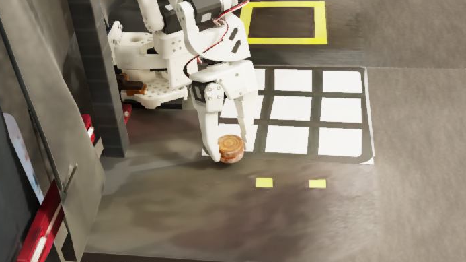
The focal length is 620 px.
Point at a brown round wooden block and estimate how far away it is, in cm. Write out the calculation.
Location: (234, 149)
Opposite edges: (228, 134), (233, 162)
Size in pixels = √((233 - 228)² + (162 - 134)²) = 28 px
Physical size ≈ 3.4 cm
Depth = focal length × physical size / size in pixels = 620 × 3.4 / 28 = 75.3 cm
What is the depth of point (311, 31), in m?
0.935
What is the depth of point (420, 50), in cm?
87.4
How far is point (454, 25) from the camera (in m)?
0.917
